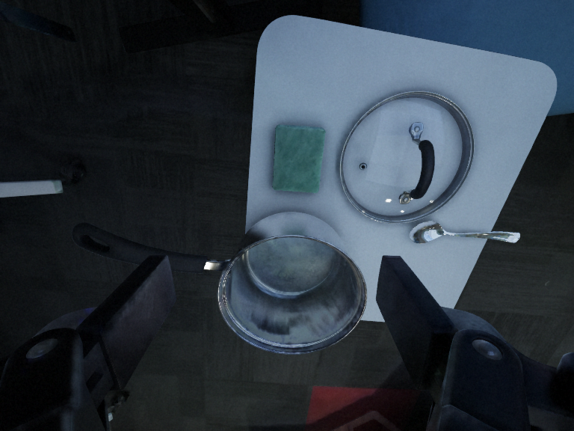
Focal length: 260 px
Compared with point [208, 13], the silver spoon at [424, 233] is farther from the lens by 59mm.
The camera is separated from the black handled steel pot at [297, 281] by 408mm.
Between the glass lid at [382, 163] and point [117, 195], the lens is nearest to the glass lid at [382, 163].
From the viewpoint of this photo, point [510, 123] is 320mm away.
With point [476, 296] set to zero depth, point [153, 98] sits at -317mm.
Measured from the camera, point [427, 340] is 65mm away.
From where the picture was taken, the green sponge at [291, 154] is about 319mm away.
